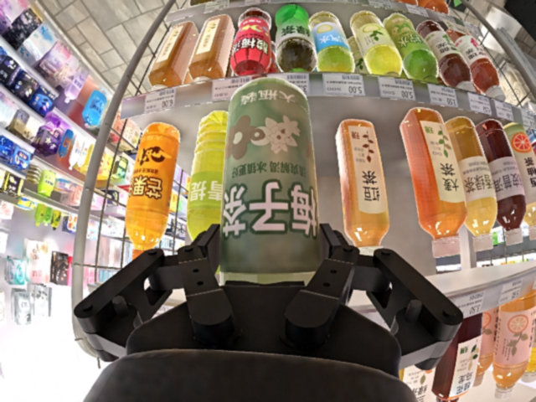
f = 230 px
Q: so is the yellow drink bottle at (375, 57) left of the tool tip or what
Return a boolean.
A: False
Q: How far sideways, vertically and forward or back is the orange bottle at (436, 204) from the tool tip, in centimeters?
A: right by 18.5, up by 0.5 and forward by 7.0
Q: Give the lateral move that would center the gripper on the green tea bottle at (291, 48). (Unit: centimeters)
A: right by 2.5
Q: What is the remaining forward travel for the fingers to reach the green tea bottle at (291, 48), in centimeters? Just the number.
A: 18.5
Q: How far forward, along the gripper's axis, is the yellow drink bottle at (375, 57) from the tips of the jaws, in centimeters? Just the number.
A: 19.5
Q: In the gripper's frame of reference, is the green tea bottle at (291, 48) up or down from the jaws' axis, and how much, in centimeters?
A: up by 20.2
